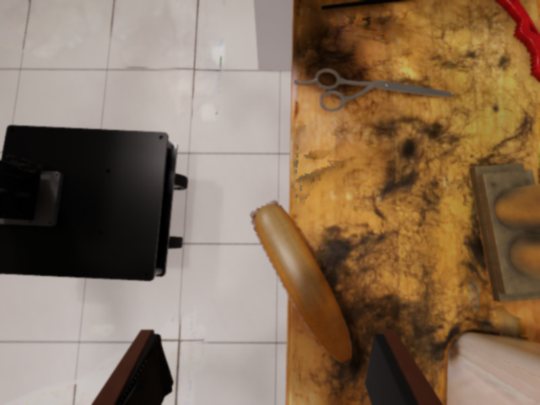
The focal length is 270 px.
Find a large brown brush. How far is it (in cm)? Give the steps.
Position in the image: (315, 286)
Edges: (261, 205), (347, 363)
Size in the image = sqrt((347 - 261)^2 + (363 - 205)^2) = 180 px
Physical size: about 14.6 cm
Distance from the camera = focal length * physical size / size in the image = 270 * 14.6 / 180 = 21.9 cm
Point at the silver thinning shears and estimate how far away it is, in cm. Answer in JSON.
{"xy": [428, 92], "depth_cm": 27.7}
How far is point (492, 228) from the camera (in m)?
0.25
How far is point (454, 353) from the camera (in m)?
0.24
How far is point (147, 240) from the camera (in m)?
0.82
